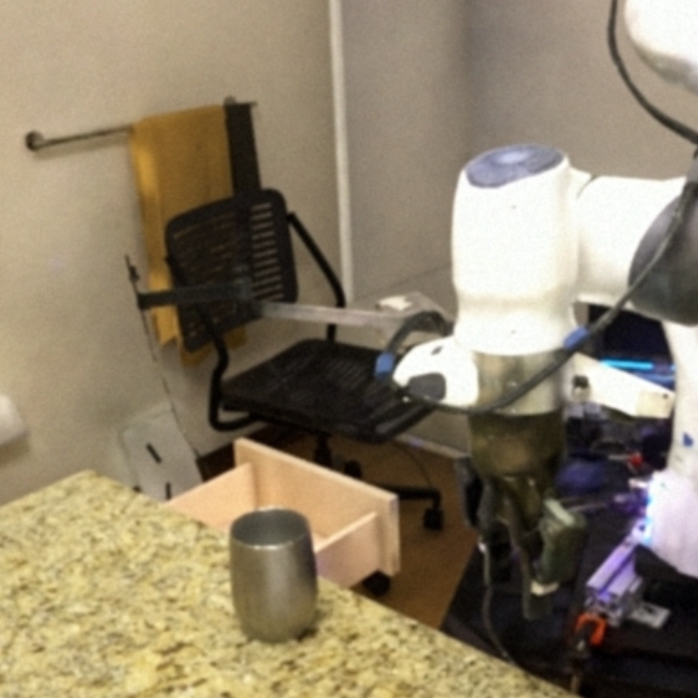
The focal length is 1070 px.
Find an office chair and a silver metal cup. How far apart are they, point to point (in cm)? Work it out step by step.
Office chair: pixel (313, 372), depth ≈ 276.0 cm
Silver metal cup: pixel (256, 551), depth ≈ 101.1 cm
Gap across the image ≈ 16.9 cm
Depth gap = 276.0 - 101.1 = 174.9 cm
Total distance = √(gap across the image² + depth gap²) = √(16.9² + 174.9²) = 175.7 cm
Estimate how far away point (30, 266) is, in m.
2.61
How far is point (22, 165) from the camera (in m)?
2.54
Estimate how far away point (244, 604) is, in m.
1.04
